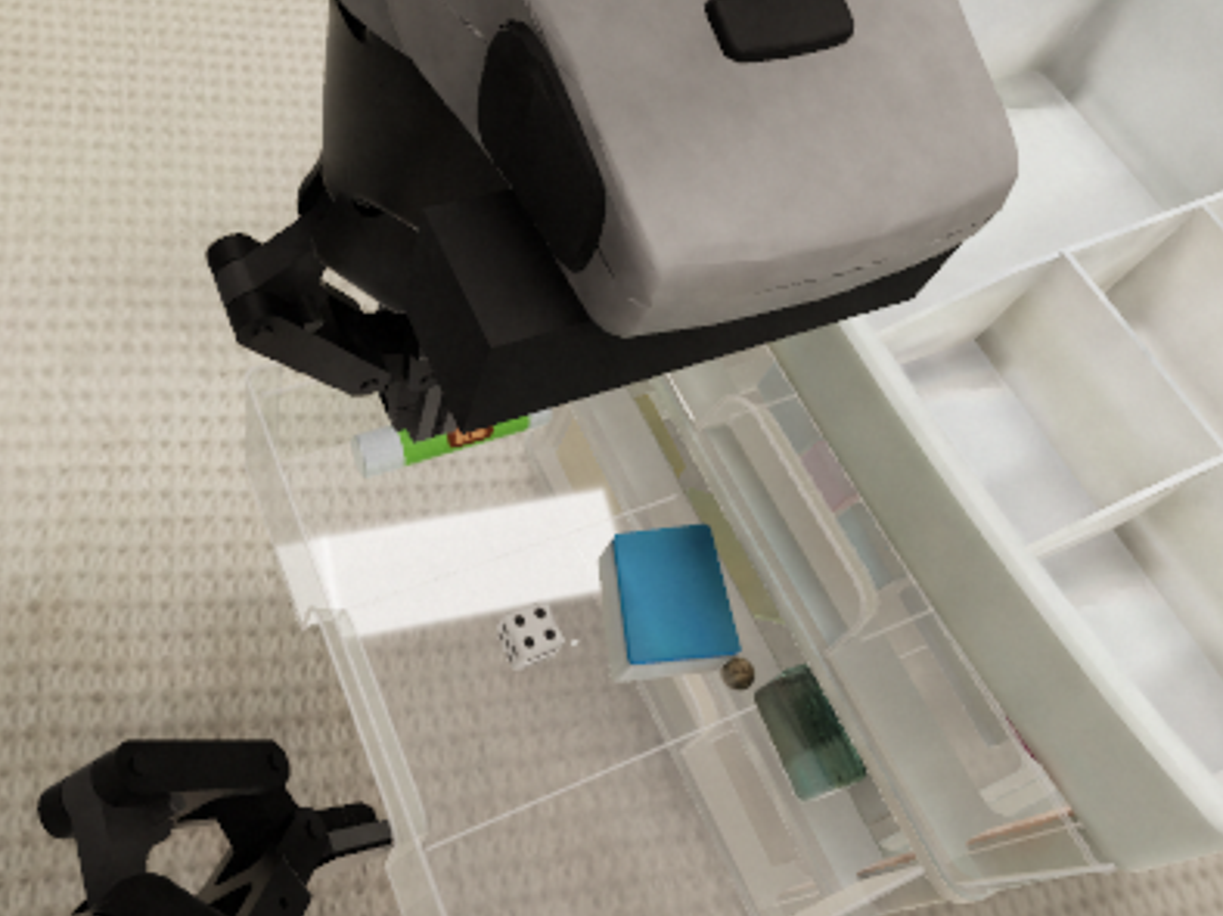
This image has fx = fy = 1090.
- Depth of the blue block at column 678, row 628 from the viewer? Roughly is fine.
- It's 14 inches away.
